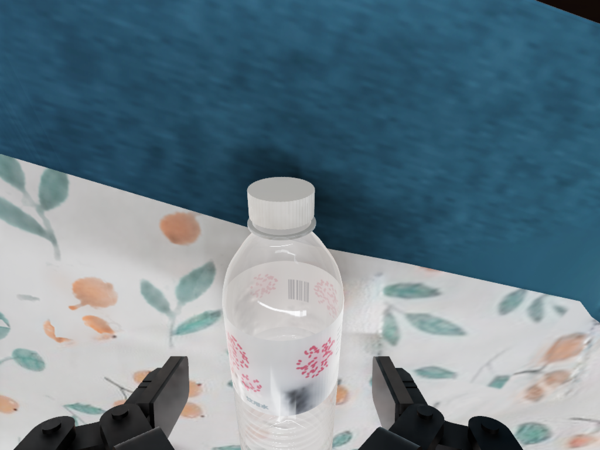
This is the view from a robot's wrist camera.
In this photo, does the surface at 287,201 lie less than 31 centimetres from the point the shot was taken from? yes
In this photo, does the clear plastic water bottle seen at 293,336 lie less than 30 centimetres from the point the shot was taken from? yes
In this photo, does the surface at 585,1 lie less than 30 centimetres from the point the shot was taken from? no
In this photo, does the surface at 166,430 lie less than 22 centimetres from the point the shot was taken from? yes
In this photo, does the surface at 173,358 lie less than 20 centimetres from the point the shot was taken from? yes
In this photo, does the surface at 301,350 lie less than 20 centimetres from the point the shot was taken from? yes
